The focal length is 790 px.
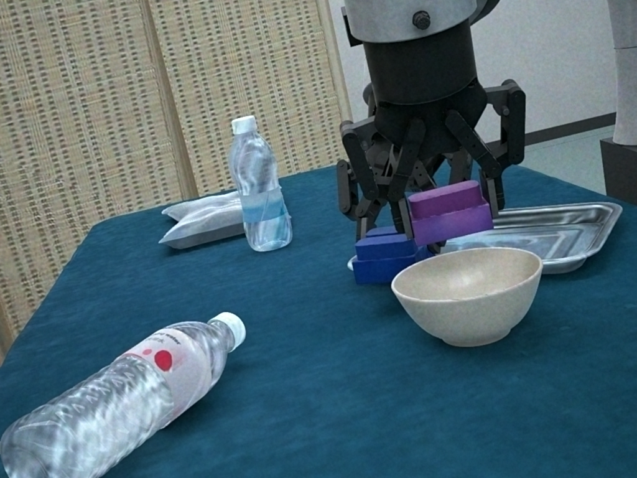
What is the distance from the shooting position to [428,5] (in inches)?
19.74

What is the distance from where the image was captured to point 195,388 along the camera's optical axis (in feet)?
1.953

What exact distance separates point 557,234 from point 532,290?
0.260 meters

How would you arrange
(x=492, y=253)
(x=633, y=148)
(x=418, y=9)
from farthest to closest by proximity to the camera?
(x=633, y=148), (x=492, y=253), (x=418, y=9)

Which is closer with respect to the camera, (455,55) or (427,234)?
(455,55)

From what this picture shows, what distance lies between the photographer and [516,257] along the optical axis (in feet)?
2.155

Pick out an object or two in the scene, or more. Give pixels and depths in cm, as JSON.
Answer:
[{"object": "clear bottle", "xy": [46, 437], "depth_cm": 49.5}, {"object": "cream bowl", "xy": [449, 291], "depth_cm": 67.9}, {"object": "purple toy block", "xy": [438, 221], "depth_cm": 61.7}, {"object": "grey bag", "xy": [214, 226], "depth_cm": 112.5}]

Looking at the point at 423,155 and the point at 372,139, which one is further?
the point at 372,139

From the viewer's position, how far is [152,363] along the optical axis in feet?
1.880

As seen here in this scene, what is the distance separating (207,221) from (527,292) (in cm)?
63.2

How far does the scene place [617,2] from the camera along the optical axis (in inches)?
44.63

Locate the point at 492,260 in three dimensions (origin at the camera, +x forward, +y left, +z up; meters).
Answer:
(0.673, -0.148, -0.018)

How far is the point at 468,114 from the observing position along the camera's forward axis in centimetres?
57.6

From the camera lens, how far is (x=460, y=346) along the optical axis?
24.48 inches

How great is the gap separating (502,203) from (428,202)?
0.059 m

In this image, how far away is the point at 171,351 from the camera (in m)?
0.589

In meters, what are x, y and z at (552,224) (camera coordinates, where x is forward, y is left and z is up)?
(0.869, -0.257, 0.015)

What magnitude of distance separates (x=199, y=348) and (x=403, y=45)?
27.1 cm
